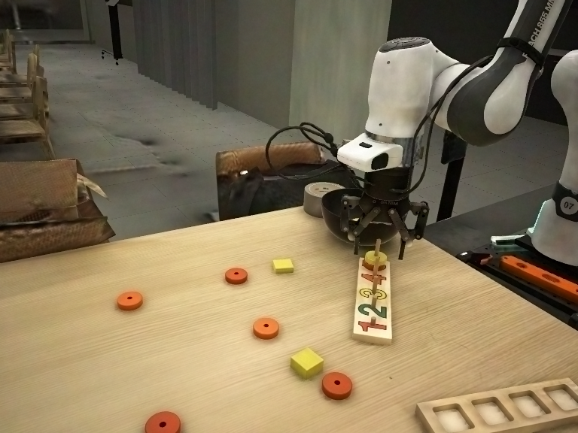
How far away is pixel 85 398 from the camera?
0.545 meters

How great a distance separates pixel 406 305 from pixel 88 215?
0.653 m

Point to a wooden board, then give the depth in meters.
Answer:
(378, 301), 0.728 meters

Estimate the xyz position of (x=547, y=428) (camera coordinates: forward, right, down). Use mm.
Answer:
(541, 295, 243)

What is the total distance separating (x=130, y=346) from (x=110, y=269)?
8.04 inches

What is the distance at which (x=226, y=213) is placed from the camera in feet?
4.704

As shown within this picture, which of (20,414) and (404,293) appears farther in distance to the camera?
(404,293)

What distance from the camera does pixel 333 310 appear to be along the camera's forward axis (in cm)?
72.2

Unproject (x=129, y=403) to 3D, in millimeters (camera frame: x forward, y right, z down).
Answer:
(542, -182, 214)

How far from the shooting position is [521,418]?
53.6 cm

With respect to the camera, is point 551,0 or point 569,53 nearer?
point 551,0

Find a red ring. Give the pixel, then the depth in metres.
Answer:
(330,381), 0.575 metres

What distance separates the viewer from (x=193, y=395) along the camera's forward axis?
21.98 inches

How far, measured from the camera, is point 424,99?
0.673 meters

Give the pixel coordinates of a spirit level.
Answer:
(522, 267)

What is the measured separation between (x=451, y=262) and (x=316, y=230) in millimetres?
267

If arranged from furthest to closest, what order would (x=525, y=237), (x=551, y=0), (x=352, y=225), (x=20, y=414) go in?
(x=525, y=237) > (x=352, y=225) > (x=551, y=0) > (x=20, y=414)

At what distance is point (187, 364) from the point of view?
0.603 meters

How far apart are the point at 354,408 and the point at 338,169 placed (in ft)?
3.250

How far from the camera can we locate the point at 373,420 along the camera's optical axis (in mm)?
539
